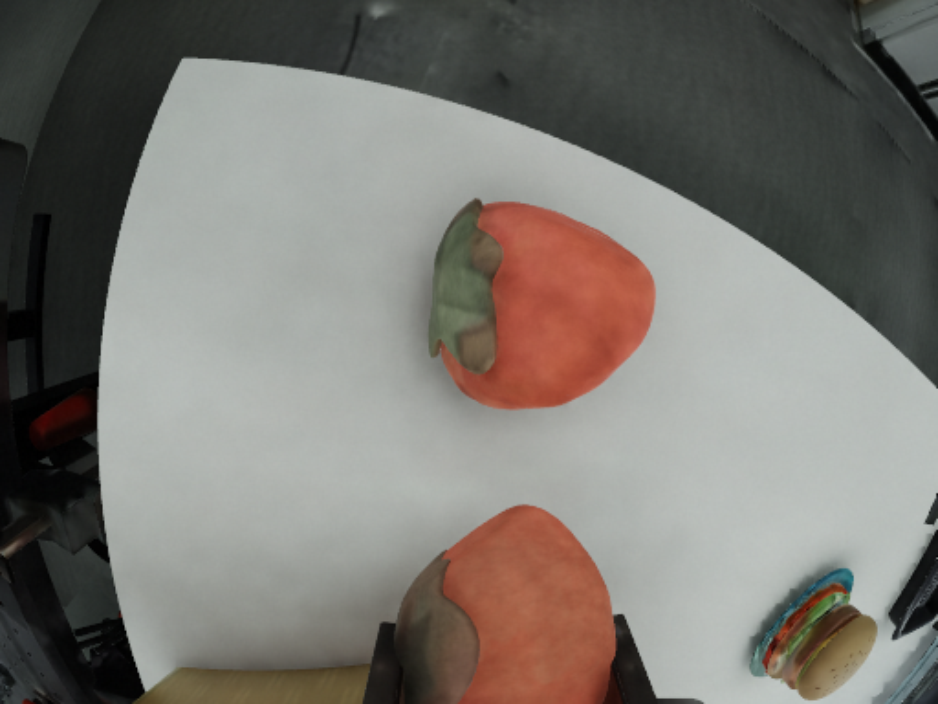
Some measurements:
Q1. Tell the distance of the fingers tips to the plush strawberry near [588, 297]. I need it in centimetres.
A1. 8.4 cm

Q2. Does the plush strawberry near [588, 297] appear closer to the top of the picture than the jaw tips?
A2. yes

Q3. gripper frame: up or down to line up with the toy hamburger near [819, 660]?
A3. down

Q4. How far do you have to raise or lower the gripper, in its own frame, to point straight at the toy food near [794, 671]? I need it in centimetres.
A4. down: 13.3 cm

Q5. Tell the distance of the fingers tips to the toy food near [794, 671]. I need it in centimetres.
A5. 23.5 cm

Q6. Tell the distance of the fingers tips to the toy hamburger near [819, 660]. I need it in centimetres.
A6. 22.9 cm

